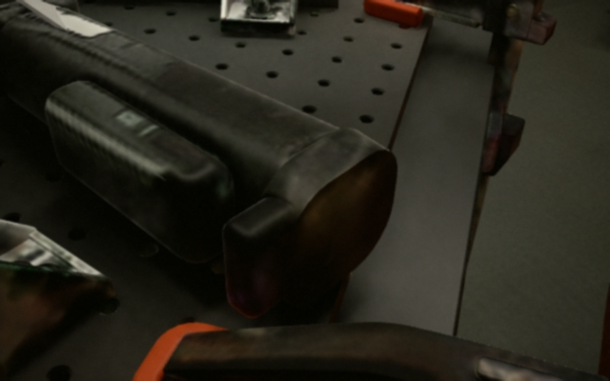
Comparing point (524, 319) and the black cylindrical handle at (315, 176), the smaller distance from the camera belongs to the black cylindrical handle at (315, 176).
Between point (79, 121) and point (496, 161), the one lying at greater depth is point (496, 161).
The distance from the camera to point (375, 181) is 18.1 centimeters.
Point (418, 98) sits 31.7 centimeters from the camera.
